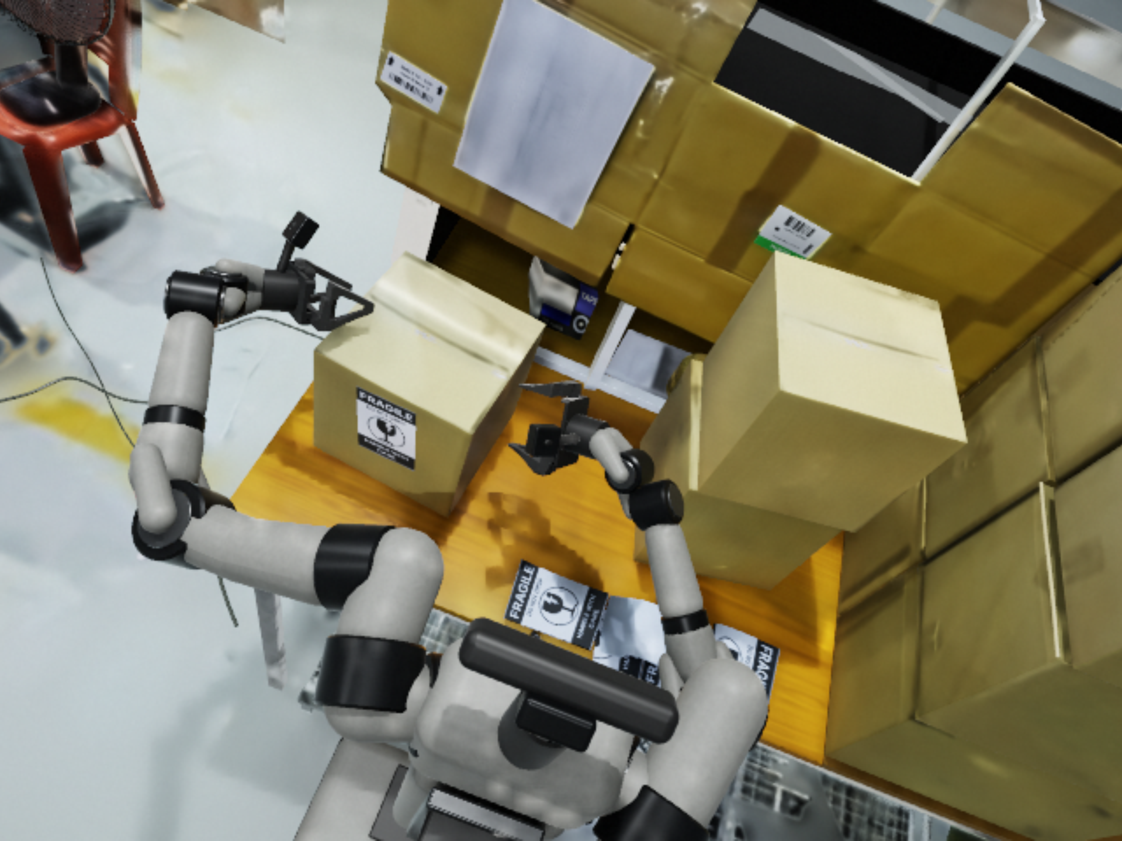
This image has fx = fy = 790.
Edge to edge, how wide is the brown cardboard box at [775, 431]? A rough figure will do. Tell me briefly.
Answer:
It's about 0.40 metres across.
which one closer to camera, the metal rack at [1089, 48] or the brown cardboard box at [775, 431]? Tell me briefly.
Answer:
The brown cardboard box is the nearer one.
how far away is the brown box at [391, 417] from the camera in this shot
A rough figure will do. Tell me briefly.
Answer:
The camera is 1.15 metres from the brown box at [391, 417].
